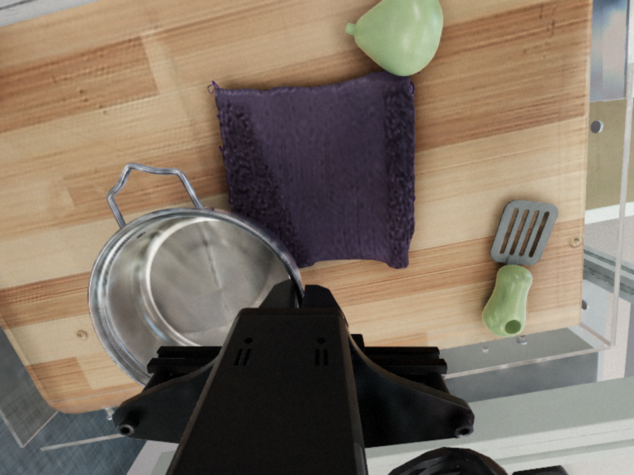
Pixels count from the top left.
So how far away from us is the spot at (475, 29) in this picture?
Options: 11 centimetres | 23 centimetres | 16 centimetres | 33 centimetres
16 centimetres

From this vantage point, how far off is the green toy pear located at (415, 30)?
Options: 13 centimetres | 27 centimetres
13 centimetres

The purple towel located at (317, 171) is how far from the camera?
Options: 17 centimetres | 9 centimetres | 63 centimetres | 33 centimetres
17 centimetres

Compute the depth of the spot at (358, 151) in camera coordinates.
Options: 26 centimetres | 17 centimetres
17 centimetres

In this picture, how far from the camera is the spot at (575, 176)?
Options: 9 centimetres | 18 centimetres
18 centimetres

